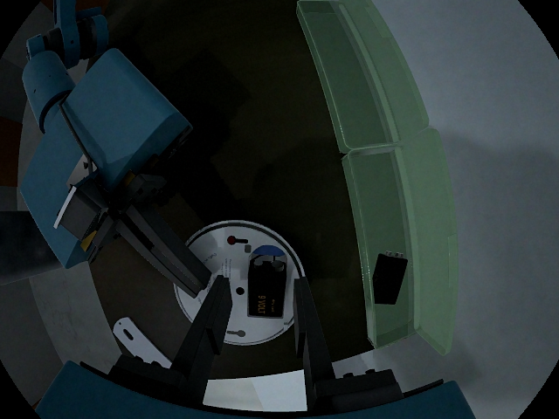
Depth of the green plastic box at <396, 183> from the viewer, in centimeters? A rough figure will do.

It's about 19 centimeters away.

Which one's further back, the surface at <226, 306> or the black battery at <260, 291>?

The black battery at <260, 291> sits farther back.

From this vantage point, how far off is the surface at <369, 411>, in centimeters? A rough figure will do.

That's 4 centimeters.

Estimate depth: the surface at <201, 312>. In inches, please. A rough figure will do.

4 inches from the camera.

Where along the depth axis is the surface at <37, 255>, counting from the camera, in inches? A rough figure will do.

9 inches.

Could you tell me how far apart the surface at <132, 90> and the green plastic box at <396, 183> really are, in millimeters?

222 millimeters or so.

